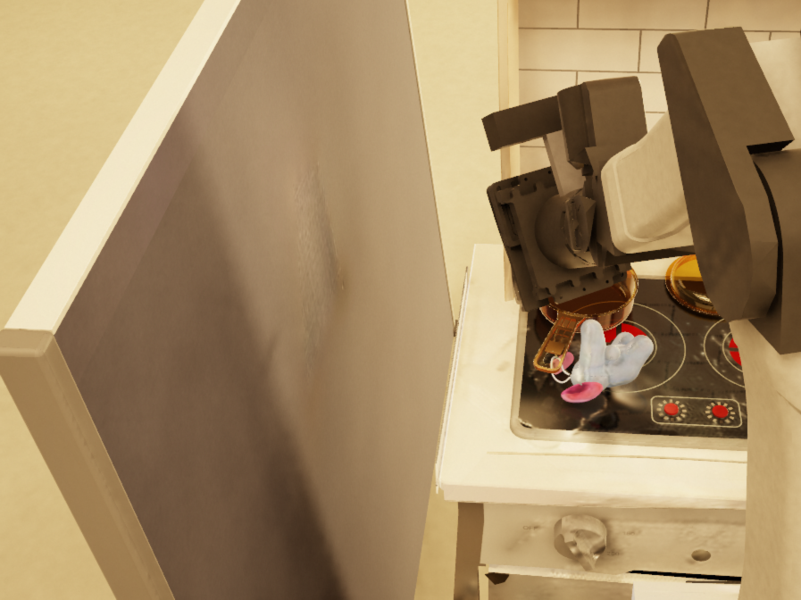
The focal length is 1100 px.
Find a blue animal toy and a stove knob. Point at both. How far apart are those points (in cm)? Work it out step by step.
Blue animal toy: pixel (627, 354), depth ≈ 85.2 cm
Stove knob: pixel (574, 541), depth ≈ 81.0 cm
Gap across the image ≈ 14.1 cm
Depth gap = 85.2 - 81.0 = 4.2 cm
Distance = √(gap across the image² + depth gap²) = √(14.1² + 4.2²) = 14.7 cm
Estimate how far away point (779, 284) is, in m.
0.40
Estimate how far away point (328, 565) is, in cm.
107.4
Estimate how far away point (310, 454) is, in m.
1.02
